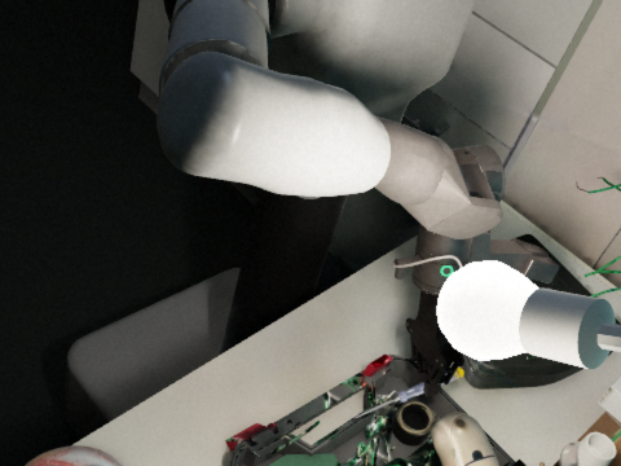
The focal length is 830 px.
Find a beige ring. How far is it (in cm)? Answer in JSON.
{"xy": [417, 436], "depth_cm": 100.7}
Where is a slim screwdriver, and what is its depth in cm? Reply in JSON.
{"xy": [413, 391], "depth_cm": 95.8}
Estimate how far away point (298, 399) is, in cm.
104.3
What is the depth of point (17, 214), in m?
2.157
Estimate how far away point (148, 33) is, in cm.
238.5
